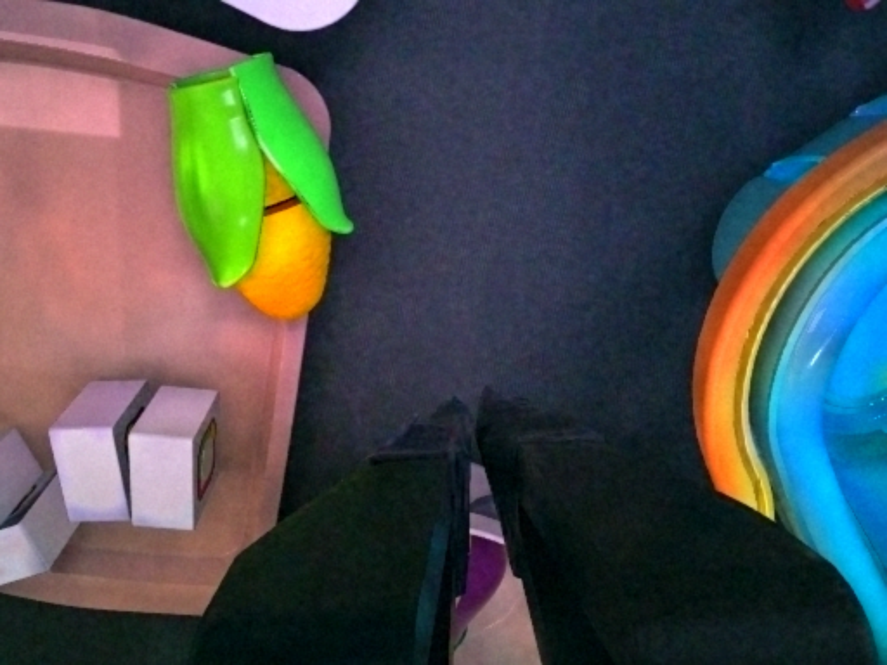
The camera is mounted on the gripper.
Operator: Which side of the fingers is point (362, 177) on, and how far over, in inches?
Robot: 1.1 inches to the left
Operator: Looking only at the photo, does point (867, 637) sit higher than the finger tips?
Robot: no
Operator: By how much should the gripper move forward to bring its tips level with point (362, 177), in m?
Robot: 0.147 metres
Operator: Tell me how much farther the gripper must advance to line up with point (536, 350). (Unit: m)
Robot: 0.138 metres
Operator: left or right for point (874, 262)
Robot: right
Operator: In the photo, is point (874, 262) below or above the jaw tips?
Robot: above
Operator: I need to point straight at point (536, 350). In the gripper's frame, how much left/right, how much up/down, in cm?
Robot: 3.2 centimetres to the right, 7.2 centimetres down
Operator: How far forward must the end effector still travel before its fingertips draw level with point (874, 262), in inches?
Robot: 0.7 inches
